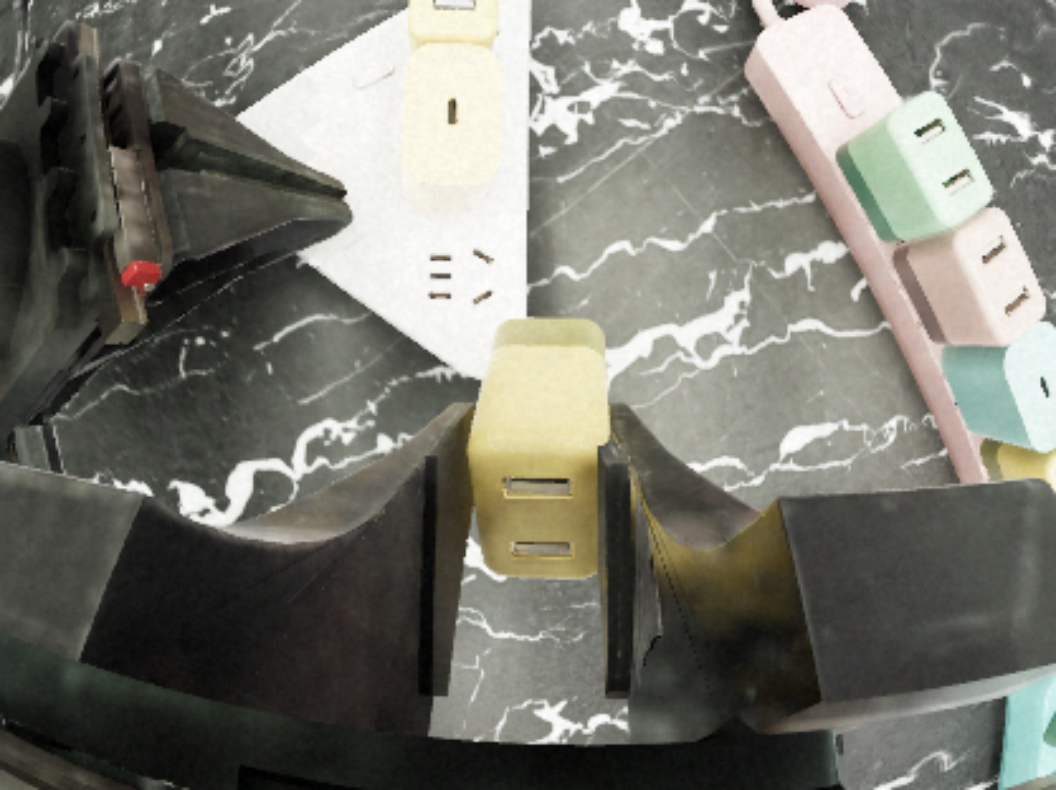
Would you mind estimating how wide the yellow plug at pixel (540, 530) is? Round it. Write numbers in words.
two centimetres
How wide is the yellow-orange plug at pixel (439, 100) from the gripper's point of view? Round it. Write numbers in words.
three centimetres
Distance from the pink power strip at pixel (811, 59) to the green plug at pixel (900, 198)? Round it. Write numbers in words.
seven centimetres
